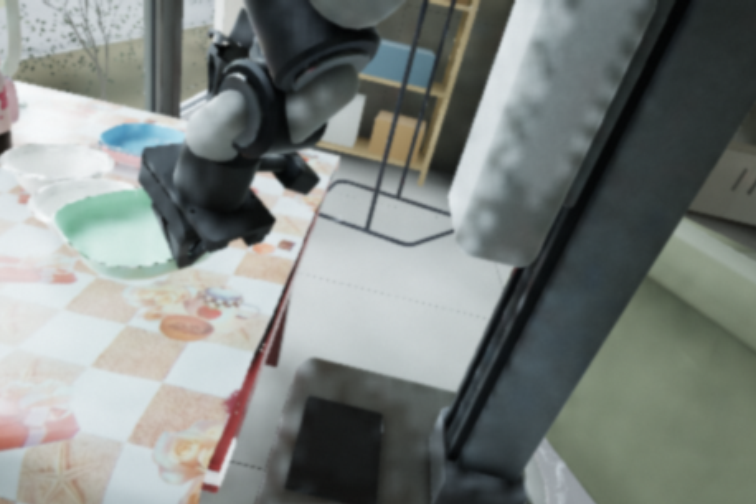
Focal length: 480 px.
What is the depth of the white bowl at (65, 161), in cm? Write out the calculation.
Actual size ≈ 13.2 cm
Edges: (11, 173), (102, 151)
Apparent size = √((102 − 11)² + (173 − 151)²) = 94 px
Depth = focal length × actual size ÷ apparent size = 480 × 13.2 ÷ 94 = 67.4 cm
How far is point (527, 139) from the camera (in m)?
0.469
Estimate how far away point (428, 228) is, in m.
2.151
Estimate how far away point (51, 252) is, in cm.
56.4
